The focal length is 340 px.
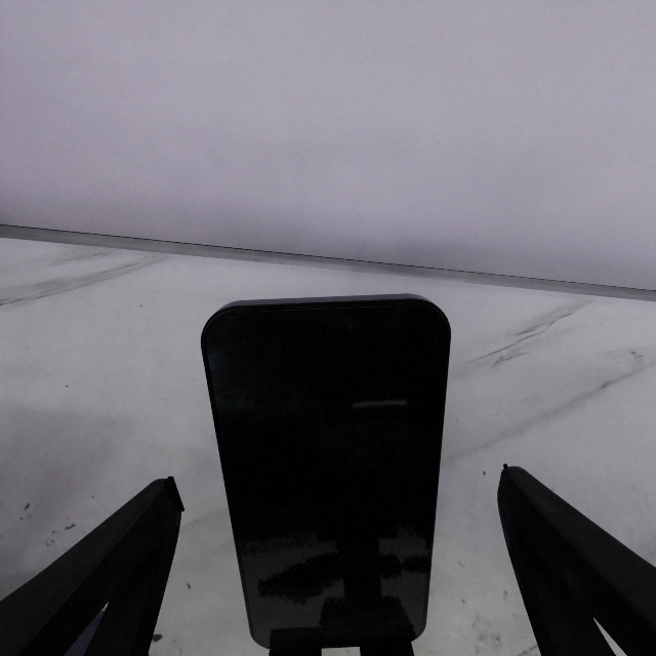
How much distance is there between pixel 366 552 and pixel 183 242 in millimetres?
326

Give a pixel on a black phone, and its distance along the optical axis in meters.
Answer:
(302, 412), 0.103 meters

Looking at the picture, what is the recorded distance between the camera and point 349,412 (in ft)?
0.339

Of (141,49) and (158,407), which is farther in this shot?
(158,407)

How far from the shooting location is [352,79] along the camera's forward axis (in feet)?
0.640

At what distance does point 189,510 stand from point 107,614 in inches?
6.12

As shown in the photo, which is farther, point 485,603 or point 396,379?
point 485,603

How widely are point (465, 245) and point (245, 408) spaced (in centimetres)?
25.6

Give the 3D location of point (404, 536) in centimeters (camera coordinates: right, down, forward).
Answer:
(2.7, 7.4, 12.0)

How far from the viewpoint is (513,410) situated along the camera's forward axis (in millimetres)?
244

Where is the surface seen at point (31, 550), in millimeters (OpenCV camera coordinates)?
(-183, 137, 210)

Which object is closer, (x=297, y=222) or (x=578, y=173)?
(x=578, y=173)

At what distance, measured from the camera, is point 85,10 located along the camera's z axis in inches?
7.40

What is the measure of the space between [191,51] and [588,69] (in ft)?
0.703

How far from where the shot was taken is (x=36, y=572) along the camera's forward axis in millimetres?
205

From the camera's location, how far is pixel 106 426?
247mm

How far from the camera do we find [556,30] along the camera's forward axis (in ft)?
0.534

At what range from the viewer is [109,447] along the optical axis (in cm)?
24.0
